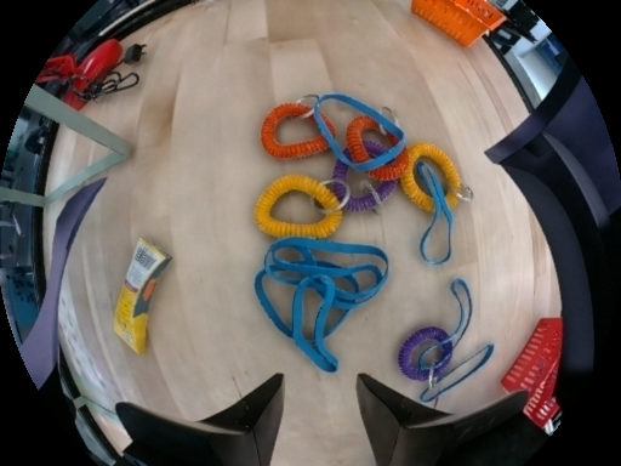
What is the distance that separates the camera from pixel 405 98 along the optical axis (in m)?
0.147

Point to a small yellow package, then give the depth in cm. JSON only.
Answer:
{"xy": [138, 285], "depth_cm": 11.6}

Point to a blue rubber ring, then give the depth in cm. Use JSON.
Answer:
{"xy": [332, 143], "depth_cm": 13.0}

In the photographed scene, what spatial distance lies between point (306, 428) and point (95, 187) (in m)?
0.206

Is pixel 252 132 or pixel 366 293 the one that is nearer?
pixel 366 293

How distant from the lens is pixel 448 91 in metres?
0.148

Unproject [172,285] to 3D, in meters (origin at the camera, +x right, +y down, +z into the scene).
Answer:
(-0.103, 0.040, 0.137)

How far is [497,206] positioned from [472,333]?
112 mm

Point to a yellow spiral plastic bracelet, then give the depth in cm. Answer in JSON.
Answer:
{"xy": [285, 186], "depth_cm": 13.1}

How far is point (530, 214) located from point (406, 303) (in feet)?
0.575

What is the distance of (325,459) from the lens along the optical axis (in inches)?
4.97

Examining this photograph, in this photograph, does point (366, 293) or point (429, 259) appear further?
point (429, 259)

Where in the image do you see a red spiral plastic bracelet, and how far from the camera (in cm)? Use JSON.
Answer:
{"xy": [266, 145], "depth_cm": 13.4}

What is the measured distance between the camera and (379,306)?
0.137 metres

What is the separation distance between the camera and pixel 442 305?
0.448 ft

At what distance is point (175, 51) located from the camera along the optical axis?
152 millimetres

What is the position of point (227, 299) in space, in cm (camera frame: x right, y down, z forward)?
(-5.7, 4.5, 13.7)

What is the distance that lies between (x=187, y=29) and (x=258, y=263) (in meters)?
0.305

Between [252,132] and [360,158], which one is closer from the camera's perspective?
[360,158]

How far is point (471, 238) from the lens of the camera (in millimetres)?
140

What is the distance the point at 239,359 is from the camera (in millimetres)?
134
